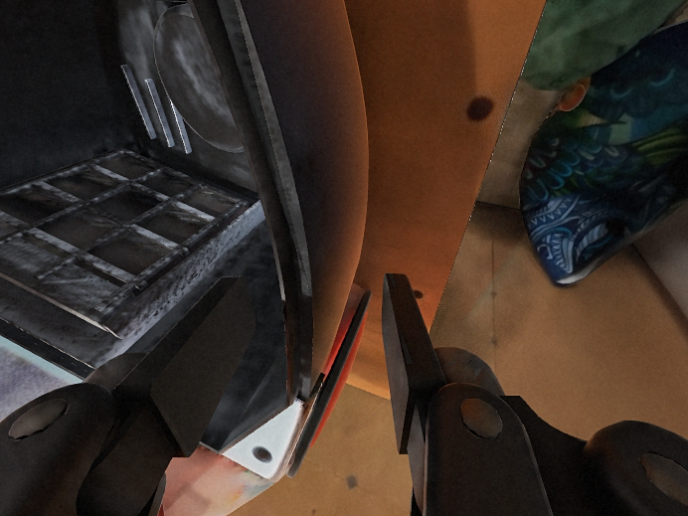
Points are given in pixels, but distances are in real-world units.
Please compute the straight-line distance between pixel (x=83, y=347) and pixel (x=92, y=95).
16.1 centimeters

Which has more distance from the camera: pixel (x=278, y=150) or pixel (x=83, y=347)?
pixel (x=83, y=347)

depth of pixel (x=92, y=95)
16.6 centimeters

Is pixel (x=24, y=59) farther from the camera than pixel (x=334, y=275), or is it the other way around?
pixel (x=24, y=59)

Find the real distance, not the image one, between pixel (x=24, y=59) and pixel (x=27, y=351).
14.8 centimeters

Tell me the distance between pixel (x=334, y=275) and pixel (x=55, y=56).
20.5 centimeters

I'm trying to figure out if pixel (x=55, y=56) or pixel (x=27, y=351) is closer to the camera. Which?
pixel (x=27, y=351)

